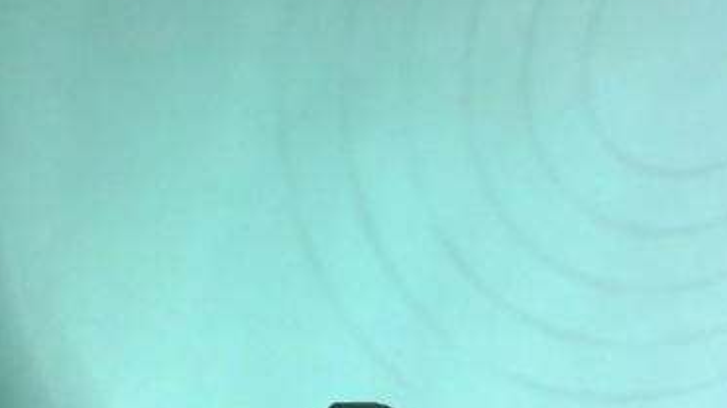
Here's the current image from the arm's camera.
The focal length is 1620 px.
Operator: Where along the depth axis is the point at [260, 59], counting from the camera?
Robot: 0.160 meters
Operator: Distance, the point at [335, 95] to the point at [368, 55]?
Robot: 0.005 meters
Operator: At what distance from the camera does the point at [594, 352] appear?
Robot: 0.190 meters
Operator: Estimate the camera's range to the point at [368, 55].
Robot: 0.165 meters
